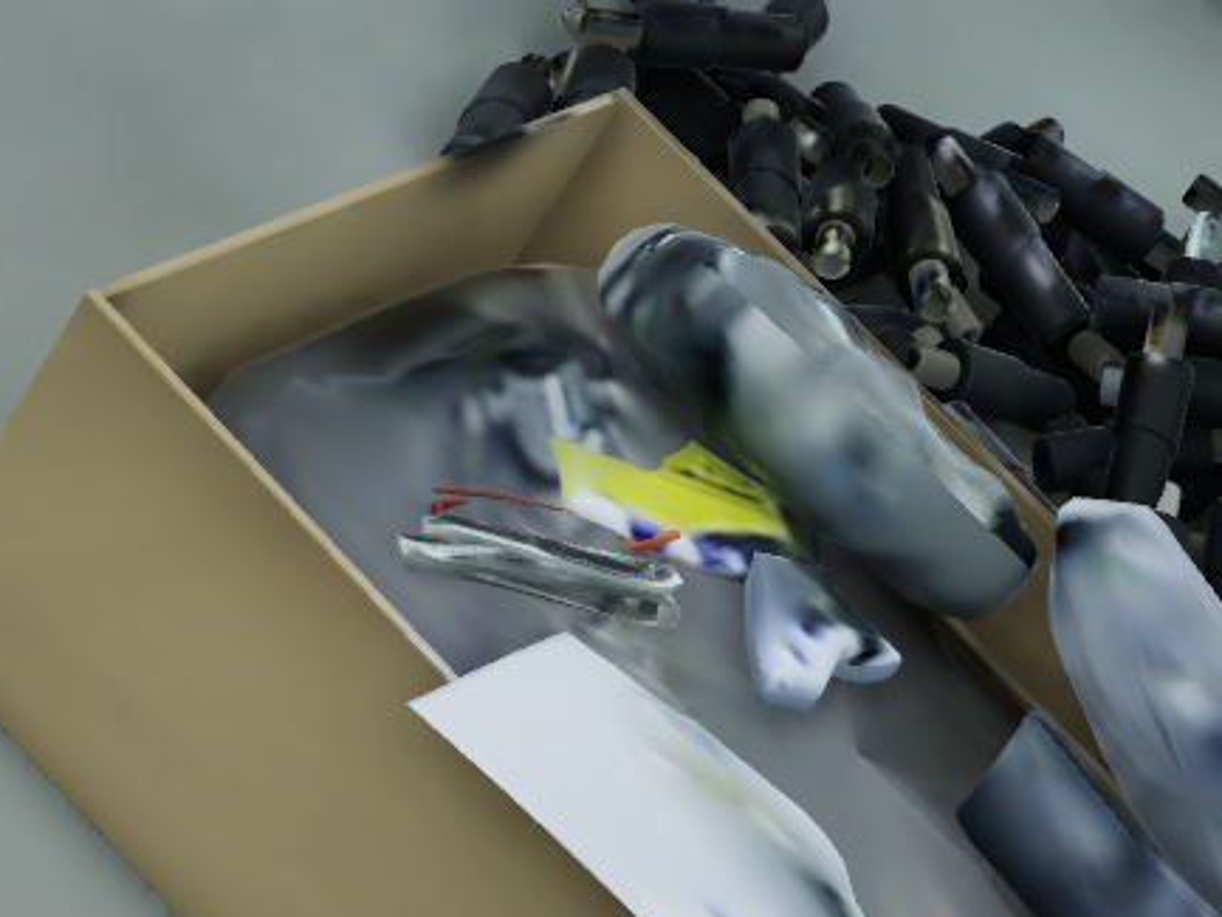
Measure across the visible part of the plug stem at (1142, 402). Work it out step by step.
Physical span ≈ 1.7 cm
Edges: (1118, 398), (1185, 411)
Span in pixels = √((1185 - 1118)² + (411 - 398)²) = 68 px
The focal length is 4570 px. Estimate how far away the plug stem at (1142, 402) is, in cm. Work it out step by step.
Distance from the camera = focal length × physical span / span in pixels = 4570 × 1.7 / 68 = 114.2 cm
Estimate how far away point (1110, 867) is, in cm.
87.6
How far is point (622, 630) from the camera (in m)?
0.892
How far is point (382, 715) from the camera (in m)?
0.852
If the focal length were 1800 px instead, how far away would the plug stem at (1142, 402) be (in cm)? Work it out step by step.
Distance from the camera = focal length × physical span / span in pixels = 1800 × 1.7 / 68 = 45.0 cm
